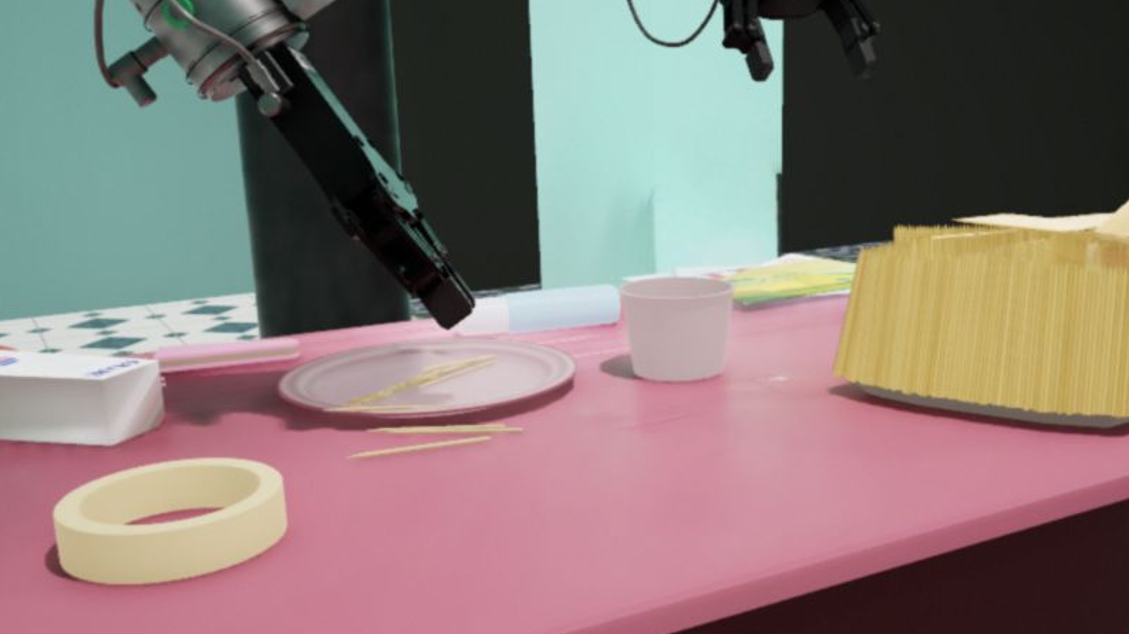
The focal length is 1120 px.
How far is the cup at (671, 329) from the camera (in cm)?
60.4
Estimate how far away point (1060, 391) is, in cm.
50.0
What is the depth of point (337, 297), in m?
0.919
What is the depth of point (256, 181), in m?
0.908
